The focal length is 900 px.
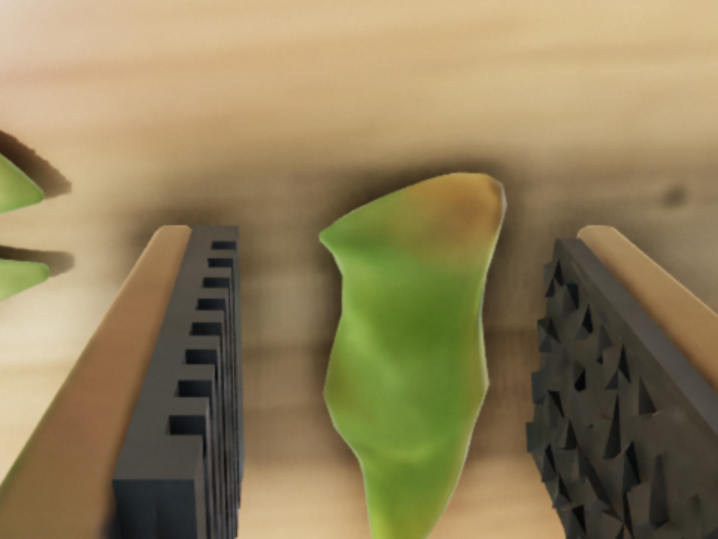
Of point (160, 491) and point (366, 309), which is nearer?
point (160, 491)

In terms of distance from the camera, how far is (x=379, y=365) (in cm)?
8.7

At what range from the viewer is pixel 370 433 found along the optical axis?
91 mm

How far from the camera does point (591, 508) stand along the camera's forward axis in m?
0.07

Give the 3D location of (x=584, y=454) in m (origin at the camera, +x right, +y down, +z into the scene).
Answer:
(0.017, 0.014, 0.071)

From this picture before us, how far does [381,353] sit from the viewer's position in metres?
0.09

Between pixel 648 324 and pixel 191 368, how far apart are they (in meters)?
0.03

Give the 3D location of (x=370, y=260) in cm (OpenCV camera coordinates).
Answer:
(0.1, -0.1, 8.1)

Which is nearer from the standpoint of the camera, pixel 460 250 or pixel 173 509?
pixel 173 509

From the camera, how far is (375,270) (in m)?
0.08

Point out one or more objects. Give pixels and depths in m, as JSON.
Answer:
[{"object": "pod shell", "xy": [400, 333], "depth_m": 0.086}]

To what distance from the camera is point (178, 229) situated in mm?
77

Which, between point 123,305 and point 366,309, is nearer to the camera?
point 123,305

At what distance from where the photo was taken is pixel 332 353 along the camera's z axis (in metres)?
0.09

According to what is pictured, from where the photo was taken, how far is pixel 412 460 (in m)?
0.09
